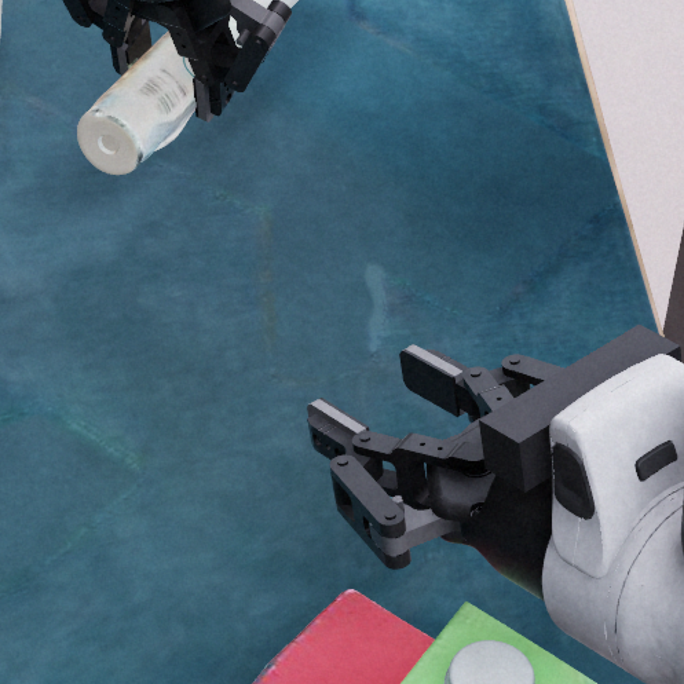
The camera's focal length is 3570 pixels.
the point at (631, 602) observed depth: 145 centimetres.
depth of the point at (632, 574): 145 centimetres.
the point at (575, 531) vs the point at (163, 79) farther: The point at (163, 79).
depth to the point at (556, 501): 147 centimetres.
the point at (330, 624) depth from viewpoint: 170 centimetres.
the point at (132, 70) distance from lens: 183 centimetres.
